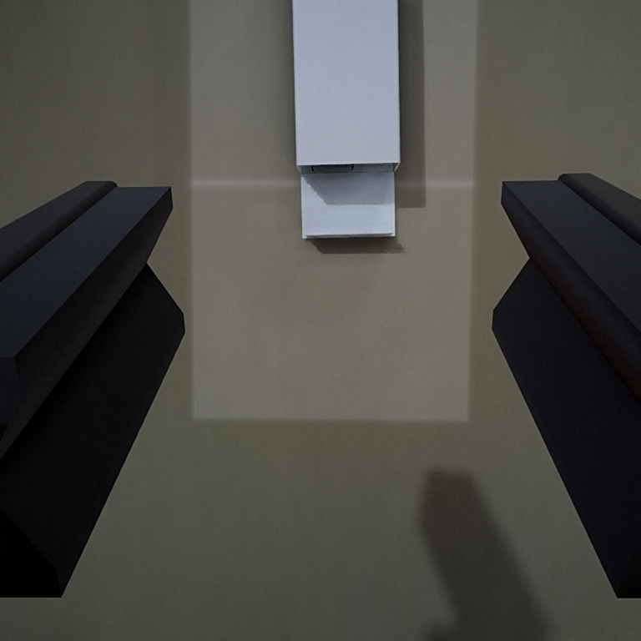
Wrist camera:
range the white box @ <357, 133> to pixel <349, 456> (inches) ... 4.0
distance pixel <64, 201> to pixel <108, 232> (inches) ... 0.5
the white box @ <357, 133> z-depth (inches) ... 8.4
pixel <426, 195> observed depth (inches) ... 9.3
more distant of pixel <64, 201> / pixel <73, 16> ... pixel <73, 16>
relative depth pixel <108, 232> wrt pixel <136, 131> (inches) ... -6.1
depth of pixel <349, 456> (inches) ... 9.6
